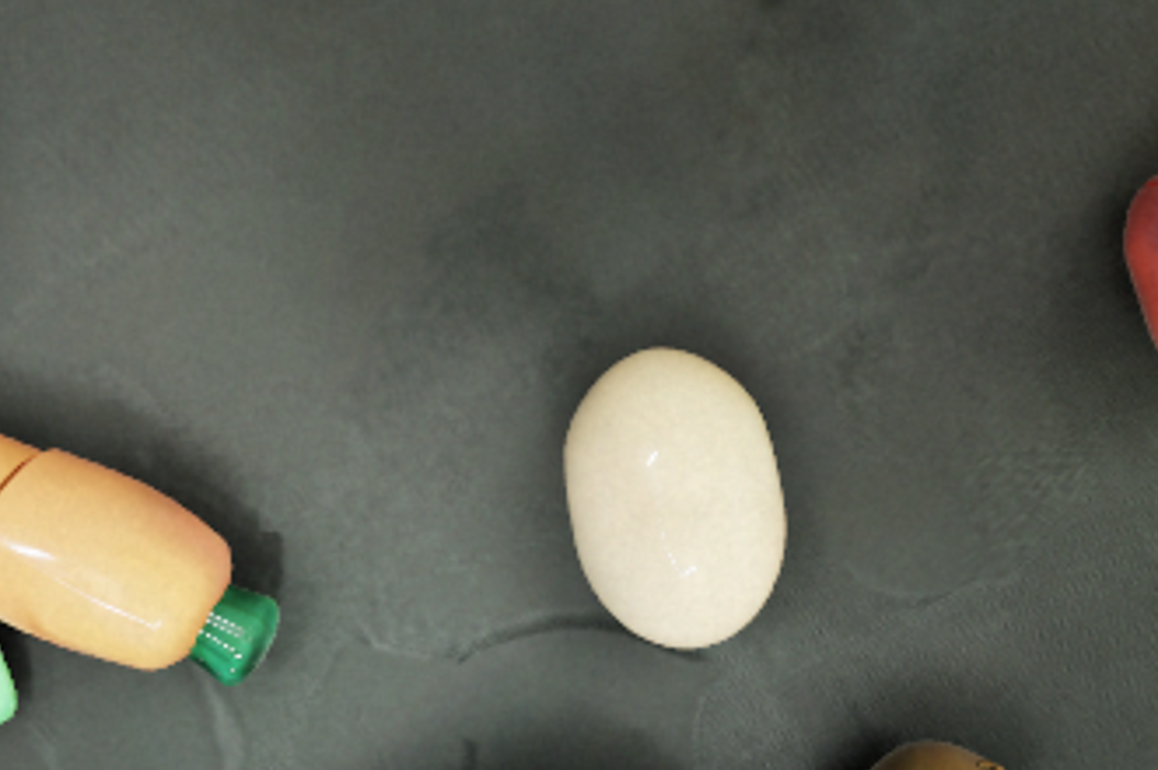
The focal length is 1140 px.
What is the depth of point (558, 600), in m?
0.26
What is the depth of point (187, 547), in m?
0.23
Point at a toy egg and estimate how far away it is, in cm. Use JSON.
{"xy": [662, 435], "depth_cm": 21.3}
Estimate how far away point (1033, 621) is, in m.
0.27
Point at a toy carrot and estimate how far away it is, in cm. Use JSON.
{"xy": [162, 603], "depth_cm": 22.1}
